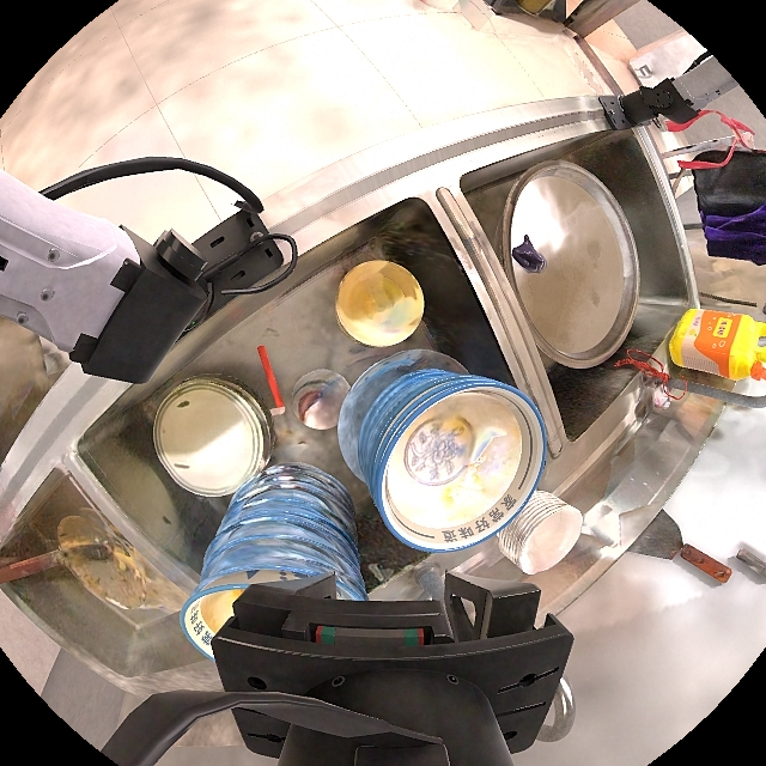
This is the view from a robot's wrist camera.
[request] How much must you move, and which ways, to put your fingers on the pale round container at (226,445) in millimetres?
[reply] left: 243, then up: 52, then forward: 286
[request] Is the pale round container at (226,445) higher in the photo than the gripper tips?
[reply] yes
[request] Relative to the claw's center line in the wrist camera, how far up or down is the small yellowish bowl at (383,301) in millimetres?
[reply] up: 262
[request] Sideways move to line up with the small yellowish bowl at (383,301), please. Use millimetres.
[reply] left: 3
